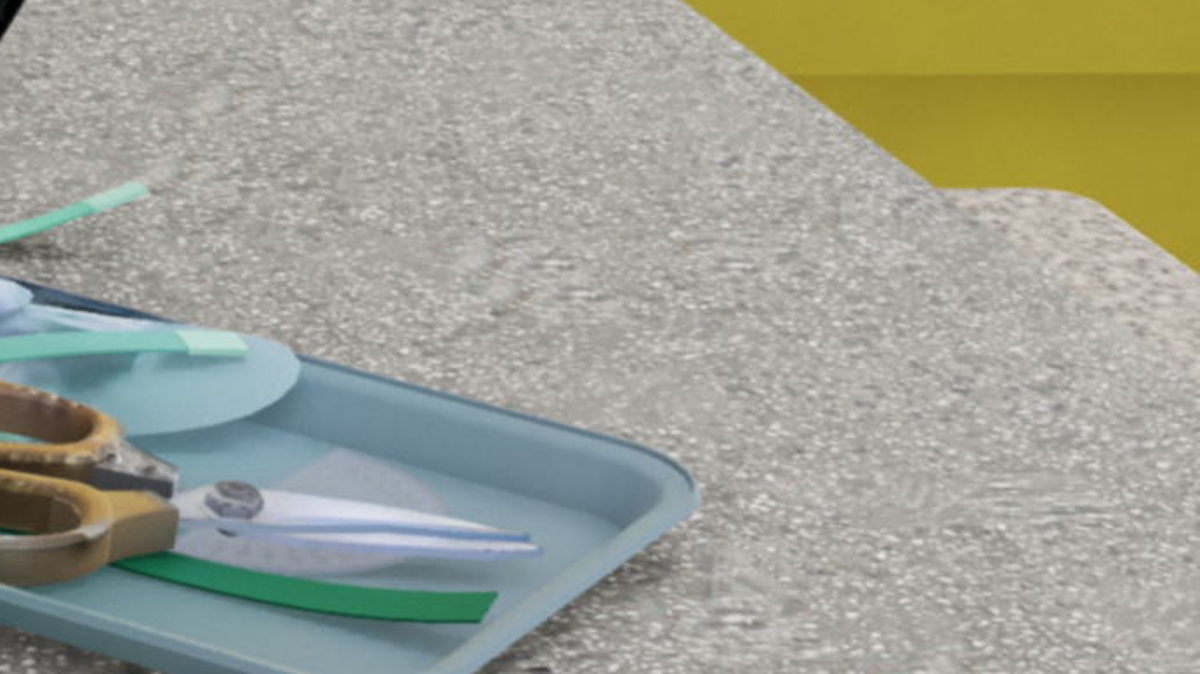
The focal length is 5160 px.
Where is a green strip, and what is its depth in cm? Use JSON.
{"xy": [195, 577], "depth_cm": 137.0}
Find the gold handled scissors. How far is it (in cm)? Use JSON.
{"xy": [91, 520], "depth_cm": 136.3}
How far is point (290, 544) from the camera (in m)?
1.384
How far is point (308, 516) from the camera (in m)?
1.389
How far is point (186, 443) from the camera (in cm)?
147.0
